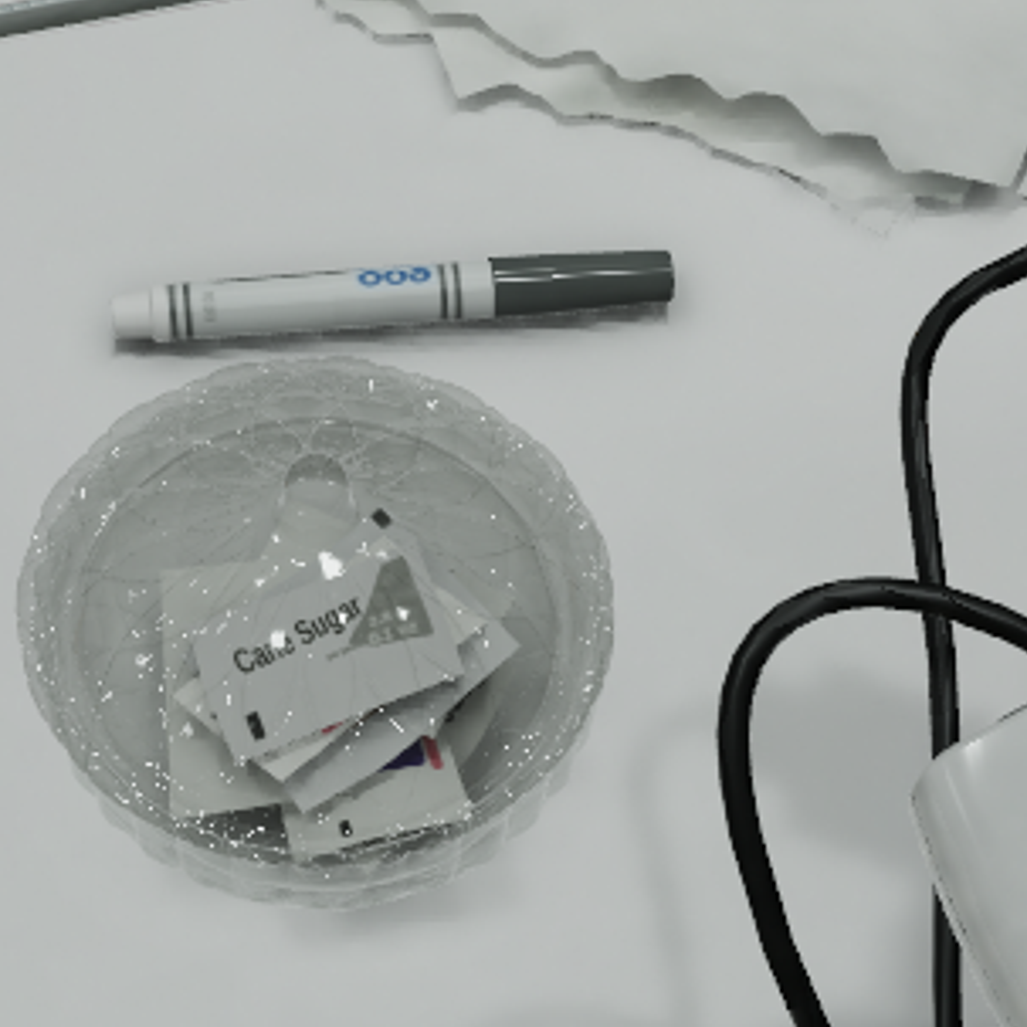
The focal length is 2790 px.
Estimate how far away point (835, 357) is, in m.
0.700
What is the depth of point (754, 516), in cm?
67.6
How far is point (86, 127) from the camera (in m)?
0.731
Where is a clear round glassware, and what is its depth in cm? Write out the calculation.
Location: (350, 615)
Edges: (16, 611), (612, 611)
Size in pixels = 612 - 16 = 596 px
Real size ~ 12.5 cm
Depth = focal length * real size / size in pixels = 2790 * 12.5 / 596 = 58.5 cm
